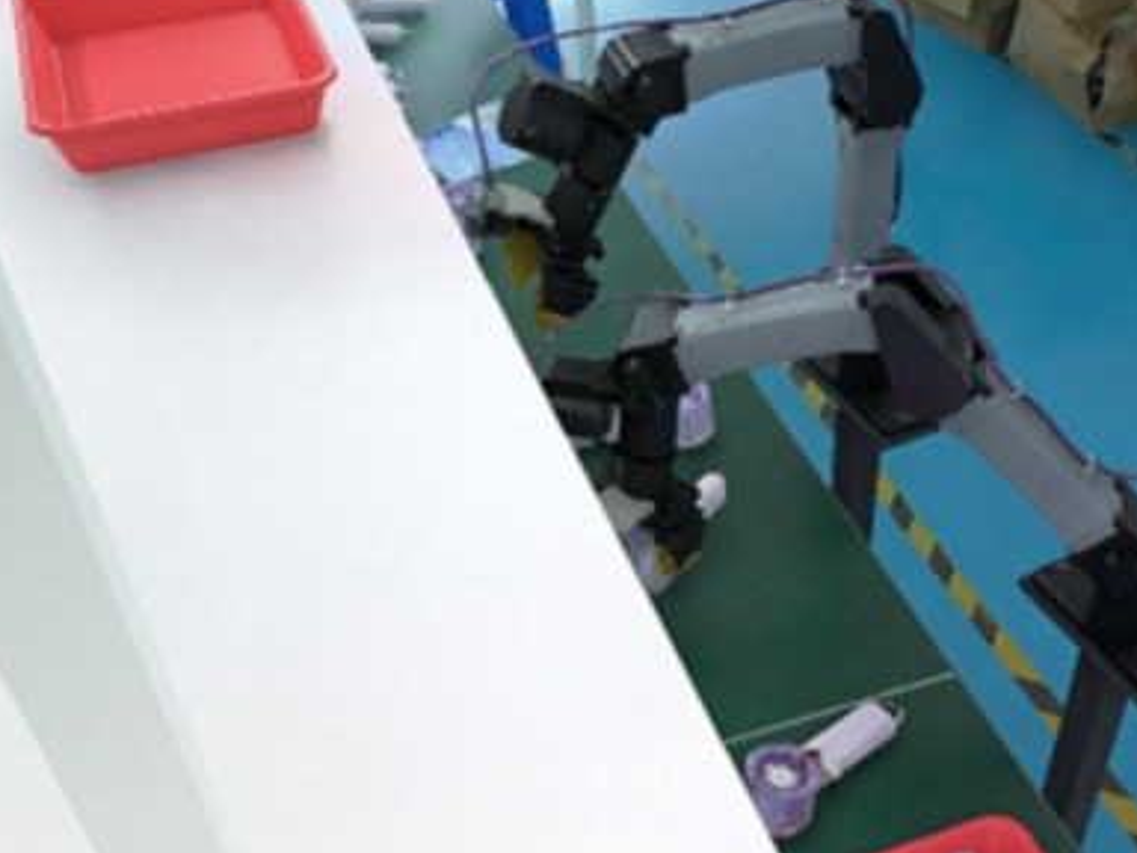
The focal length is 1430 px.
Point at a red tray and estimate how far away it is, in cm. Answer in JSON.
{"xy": [173, 66], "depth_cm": 127.0}
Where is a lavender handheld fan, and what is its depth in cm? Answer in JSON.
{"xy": [789, 813], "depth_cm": 123.7}
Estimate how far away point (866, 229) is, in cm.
151.4
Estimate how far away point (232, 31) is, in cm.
132.0
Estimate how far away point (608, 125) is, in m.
1.33
